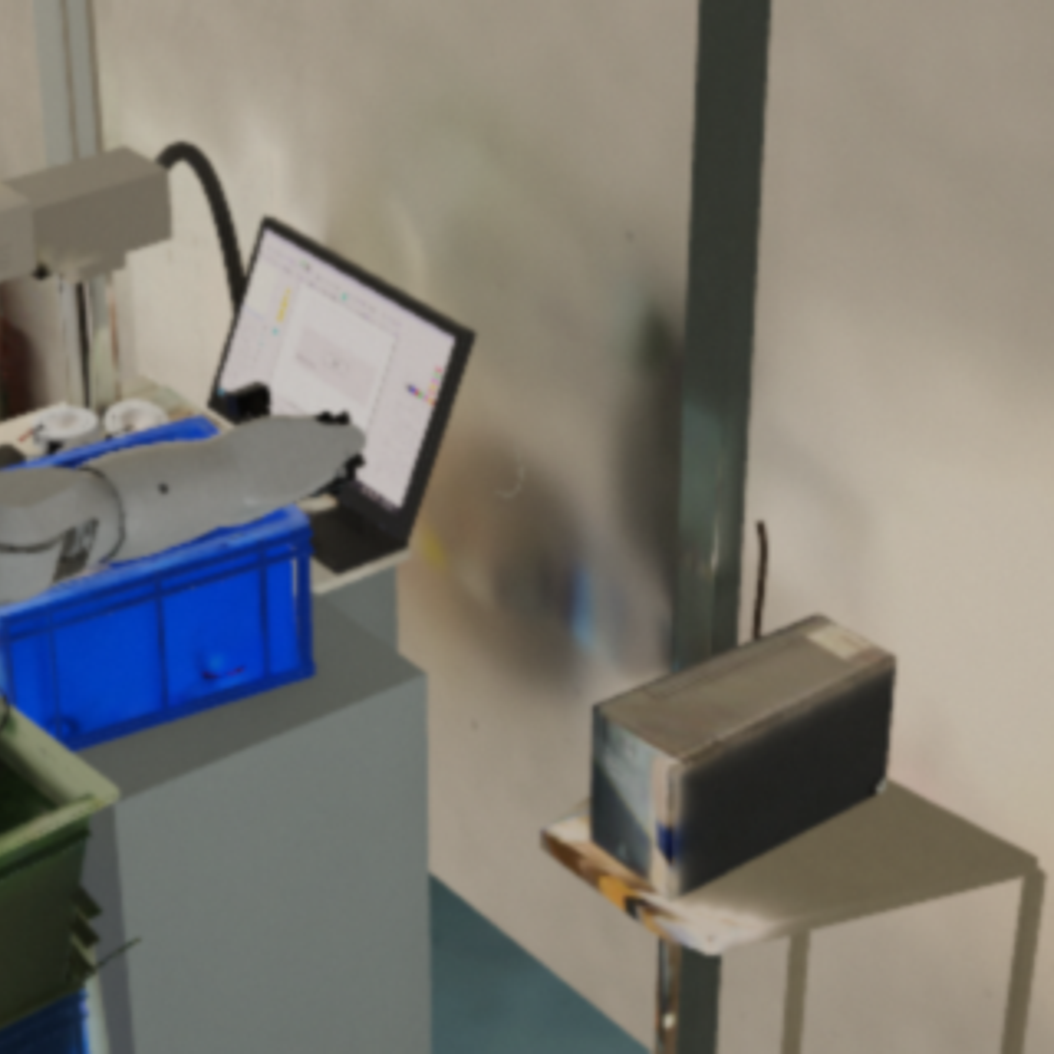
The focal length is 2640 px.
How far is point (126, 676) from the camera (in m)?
2.99
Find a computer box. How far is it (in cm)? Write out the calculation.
Pixel: (693, 805)
Endpoints: (589, 820), (892, 697)
Size in the image = sqrt((892 - 589)^2 + (820 - 697)^2) = 327 px
Physical size: about 36.0 cm
Distance = focal length * physical size / size in the image = 2640 * 36.0 / 327 = 290.6 cm
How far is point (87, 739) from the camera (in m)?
2.99
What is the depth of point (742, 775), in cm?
279.6
